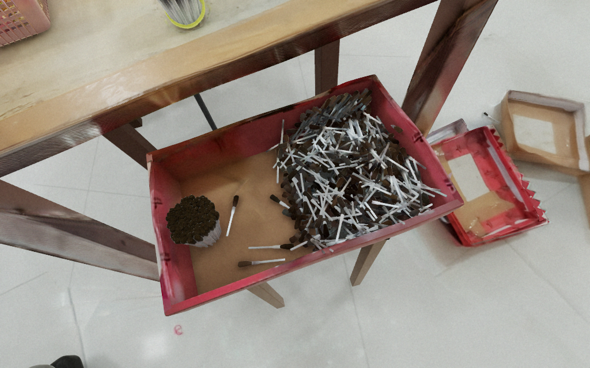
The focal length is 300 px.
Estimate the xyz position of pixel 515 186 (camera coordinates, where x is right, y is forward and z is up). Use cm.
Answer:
(68.6, 93.5, -0.6)

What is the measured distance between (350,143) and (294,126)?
88 millimetres

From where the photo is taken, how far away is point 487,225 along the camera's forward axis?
2.911 ft

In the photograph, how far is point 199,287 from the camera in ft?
1.19

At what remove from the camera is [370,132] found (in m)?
0.43

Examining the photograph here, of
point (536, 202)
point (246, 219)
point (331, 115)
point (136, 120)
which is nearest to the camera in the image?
point (246, 219)

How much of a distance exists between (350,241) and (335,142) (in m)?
0.15

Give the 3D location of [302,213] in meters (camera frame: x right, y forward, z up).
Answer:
(0.009, 0.392, -0.039)

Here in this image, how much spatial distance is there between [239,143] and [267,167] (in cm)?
5.4

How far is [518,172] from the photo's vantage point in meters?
0.94

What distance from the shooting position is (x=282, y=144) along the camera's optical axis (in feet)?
1.42

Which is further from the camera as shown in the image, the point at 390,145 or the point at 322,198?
the point at 390,145

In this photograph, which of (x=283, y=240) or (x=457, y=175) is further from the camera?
(x=457, y=175)

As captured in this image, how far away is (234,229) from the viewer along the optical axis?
1.300 feet

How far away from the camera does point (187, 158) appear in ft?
1.41

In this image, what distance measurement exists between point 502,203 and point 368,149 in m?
0.73

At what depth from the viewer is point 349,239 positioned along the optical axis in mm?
340
